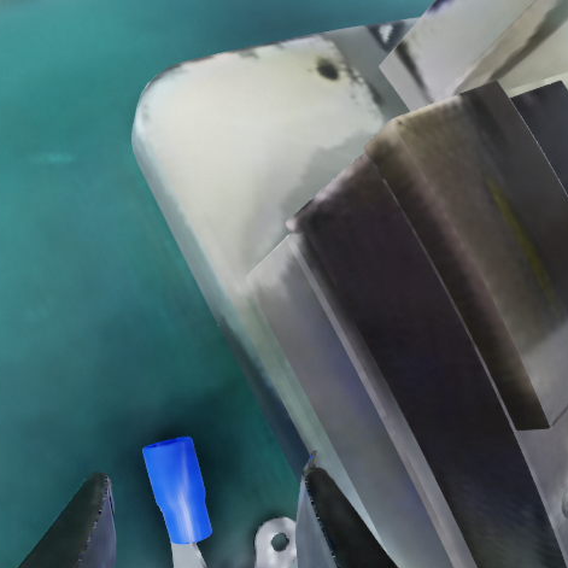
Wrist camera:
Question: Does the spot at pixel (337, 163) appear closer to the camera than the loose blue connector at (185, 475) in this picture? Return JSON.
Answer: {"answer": false}

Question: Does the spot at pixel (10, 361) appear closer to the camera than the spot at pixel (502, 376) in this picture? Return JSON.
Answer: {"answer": false}

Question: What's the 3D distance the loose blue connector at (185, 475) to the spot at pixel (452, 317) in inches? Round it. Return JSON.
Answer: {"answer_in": 3}

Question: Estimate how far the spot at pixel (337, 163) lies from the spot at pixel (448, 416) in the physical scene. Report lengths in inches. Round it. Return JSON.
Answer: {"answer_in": 3}

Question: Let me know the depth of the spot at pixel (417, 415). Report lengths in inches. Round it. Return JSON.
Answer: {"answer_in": 4}

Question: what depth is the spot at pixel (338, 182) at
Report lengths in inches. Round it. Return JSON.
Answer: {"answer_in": 4}

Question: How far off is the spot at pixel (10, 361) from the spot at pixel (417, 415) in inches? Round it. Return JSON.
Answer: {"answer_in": 4}

